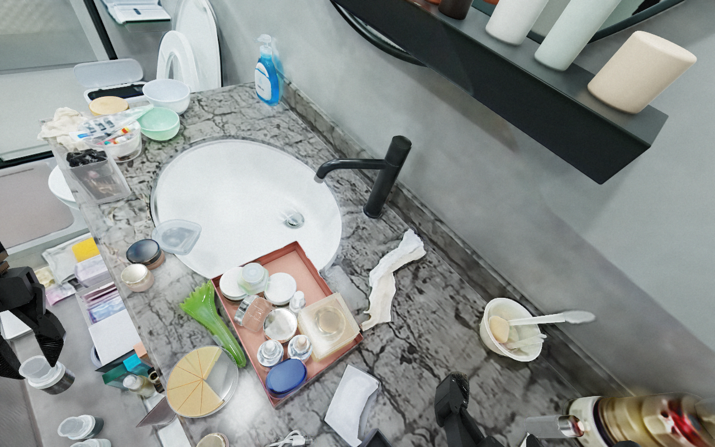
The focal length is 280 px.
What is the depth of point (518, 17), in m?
0.285
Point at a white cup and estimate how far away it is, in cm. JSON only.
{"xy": [525, 339], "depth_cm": 48.9}
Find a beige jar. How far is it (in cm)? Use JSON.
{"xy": [648, 72], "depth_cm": 23.3}
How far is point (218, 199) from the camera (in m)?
0.756
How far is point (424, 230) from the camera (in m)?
0.635
